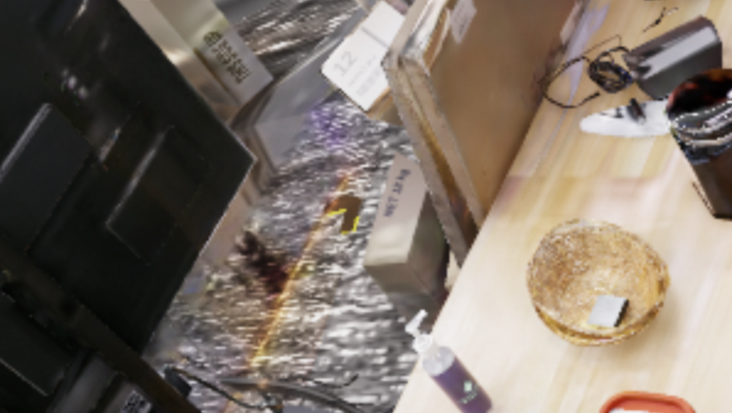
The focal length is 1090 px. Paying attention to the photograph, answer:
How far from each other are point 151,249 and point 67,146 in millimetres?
306

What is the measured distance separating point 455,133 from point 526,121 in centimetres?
27.1

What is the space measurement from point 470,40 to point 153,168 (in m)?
0.884

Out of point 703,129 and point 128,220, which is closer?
point 703,129

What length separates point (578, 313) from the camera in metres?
1.583

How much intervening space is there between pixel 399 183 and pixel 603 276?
151.8 cm

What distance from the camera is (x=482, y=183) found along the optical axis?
181.7 cm

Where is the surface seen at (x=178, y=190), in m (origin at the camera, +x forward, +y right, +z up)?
(2.366, -0.411, 0.035)

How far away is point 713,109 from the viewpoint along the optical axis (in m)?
1.488

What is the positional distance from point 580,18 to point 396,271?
1.034m

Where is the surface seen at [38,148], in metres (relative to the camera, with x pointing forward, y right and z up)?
(2.076, -0.637, 0.113)

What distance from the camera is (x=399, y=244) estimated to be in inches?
115.35

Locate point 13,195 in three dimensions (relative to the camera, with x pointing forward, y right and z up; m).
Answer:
(2.032, -0.673, 0.022)

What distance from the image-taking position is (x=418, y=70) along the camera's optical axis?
159.3 cm

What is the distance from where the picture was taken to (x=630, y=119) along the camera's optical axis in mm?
1811

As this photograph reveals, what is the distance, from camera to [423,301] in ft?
9.837

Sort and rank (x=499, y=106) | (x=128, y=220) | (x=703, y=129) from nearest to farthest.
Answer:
(x=703, y=129)
(x=499, y=106)
(x=128, y=220)

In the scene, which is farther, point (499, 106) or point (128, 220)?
point (128, 220)

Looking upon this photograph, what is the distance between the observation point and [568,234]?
1.625 meters

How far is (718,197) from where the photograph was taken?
1.562 metres

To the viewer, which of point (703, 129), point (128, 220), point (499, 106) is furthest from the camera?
point (128, 220)

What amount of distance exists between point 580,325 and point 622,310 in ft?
0.200
